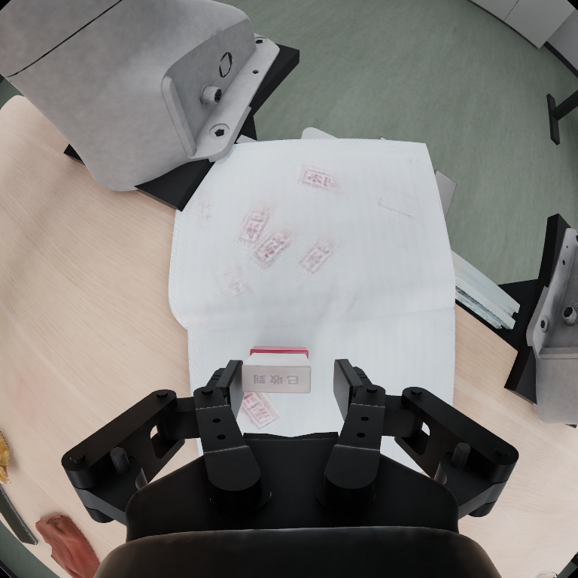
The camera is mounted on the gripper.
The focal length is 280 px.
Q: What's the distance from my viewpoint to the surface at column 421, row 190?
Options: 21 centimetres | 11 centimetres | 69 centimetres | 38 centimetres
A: 21 centimetres
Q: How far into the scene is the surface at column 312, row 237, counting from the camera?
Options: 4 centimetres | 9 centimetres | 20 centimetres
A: 20 centimetres
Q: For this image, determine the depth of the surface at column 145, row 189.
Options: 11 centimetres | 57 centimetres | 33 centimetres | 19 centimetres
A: 19 centimetres
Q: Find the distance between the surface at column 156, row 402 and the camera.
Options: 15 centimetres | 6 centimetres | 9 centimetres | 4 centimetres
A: 9 centimetres
